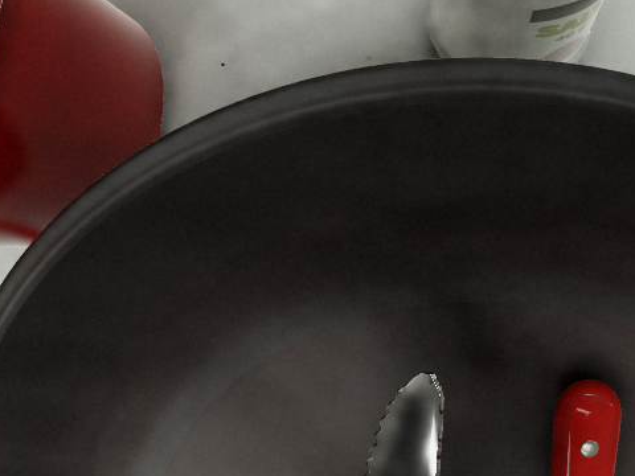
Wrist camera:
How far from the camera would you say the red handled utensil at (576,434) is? roughly 10.7 centimeters
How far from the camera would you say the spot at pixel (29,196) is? roughly 11.4 centimeters
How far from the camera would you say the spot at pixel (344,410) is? roughly 13.3 centimeters
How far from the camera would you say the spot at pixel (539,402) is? roughly 12.0 centimeters
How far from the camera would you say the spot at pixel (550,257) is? roughly 11.5 centimeters
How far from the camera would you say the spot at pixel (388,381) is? roughly 13.0 centimeters
